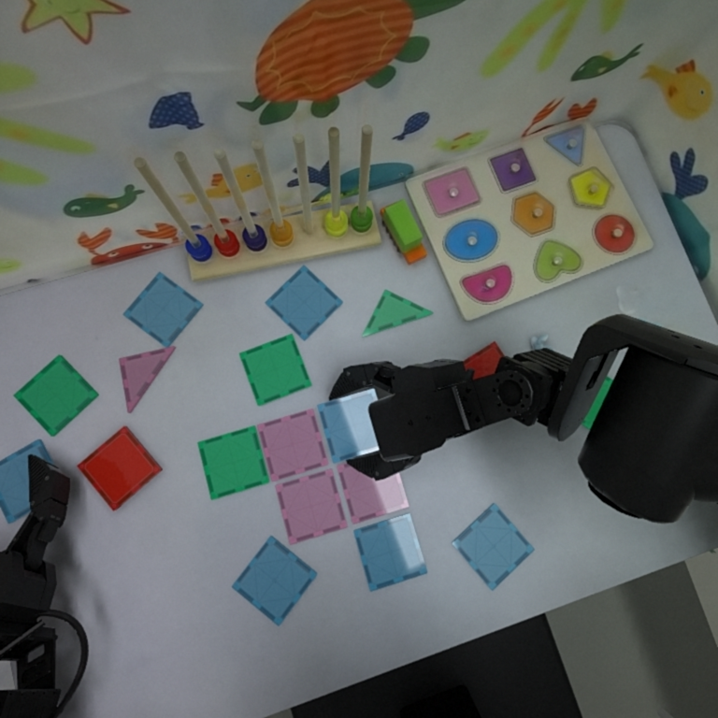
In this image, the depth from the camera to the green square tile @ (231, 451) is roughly 582 millimeters.
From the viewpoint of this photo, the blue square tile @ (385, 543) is 571 millimeters away.
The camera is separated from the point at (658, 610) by 1290 millimeters.
